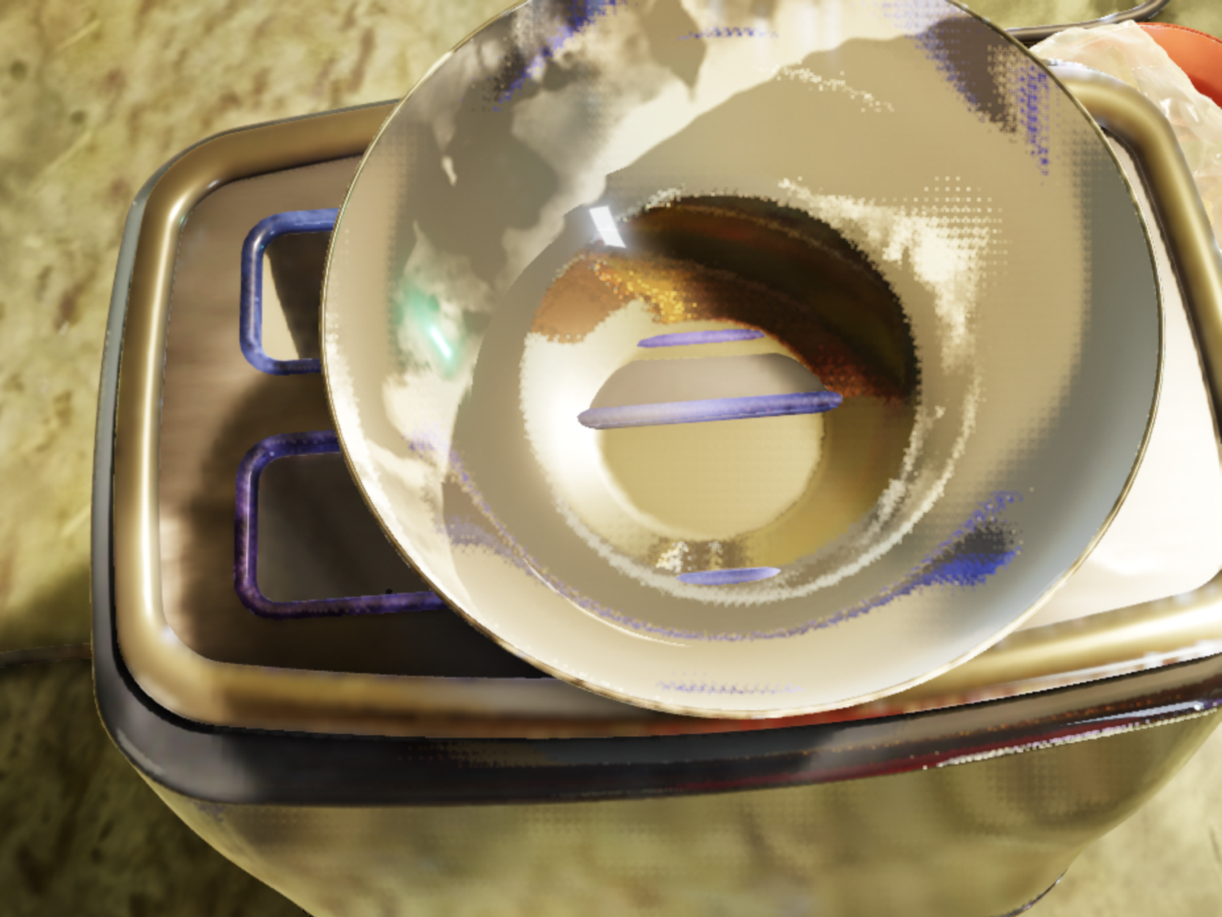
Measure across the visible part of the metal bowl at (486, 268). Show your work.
Physical size ≈ 12.3 cm
Edge pixels: (320, 359), (1165, 359)
Size in pixels = 1165 - 320 = 845 px
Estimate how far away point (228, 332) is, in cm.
24.8
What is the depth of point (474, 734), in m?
0.216
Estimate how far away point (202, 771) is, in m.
0.221
